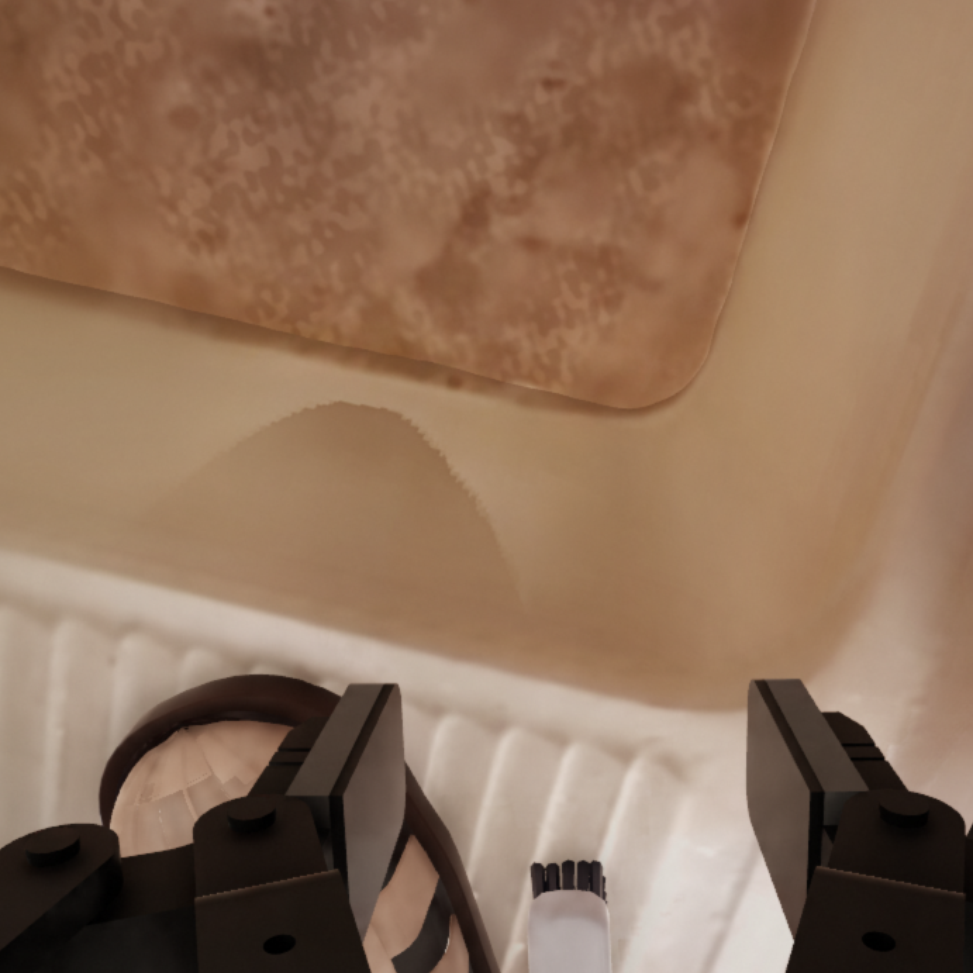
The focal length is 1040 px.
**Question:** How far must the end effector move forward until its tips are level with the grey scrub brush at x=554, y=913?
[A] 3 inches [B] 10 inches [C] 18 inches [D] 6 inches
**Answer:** D

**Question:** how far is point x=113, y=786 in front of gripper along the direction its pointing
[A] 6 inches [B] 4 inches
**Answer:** A

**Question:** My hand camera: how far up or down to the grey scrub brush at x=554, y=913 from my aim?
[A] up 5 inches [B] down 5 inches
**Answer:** B

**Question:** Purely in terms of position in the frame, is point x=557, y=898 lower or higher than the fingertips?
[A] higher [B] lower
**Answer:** B

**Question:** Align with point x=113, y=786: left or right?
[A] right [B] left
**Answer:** B

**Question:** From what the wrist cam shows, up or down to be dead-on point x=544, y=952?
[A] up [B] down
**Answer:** B

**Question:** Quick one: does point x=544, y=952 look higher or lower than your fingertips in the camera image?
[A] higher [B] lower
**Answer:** B

